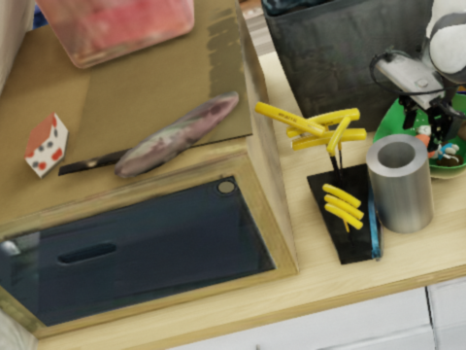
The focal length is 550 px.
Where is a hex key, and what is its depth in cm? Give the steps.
Pixel: (307, 126)
Endpoints: (255, 105), (325, 132)
Apparent size = √((325 - 255)² + (132 - 105)²) = 75 px
Actual size ≈ 13.3 cm
Distance = focal length × actual size / apparent size = 550 × 13.3 / 75 = 97.5 cm
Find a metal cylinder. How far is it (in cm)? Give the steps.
Pixel: (402, 211)
Endpoints: (394, 134), (405, 234)
Apparent size = √((405 - 394)² + (234 - 134)²) = 101 px
Actual size ≈ 18.4 cm
Distance = focal length × actual size / apparent size = 550 × 18.4 / 101 = 100.2 cm
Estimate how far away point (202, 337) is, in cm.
101.3
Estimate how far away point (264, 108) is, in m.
0.961
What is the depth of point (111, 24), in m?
1.035
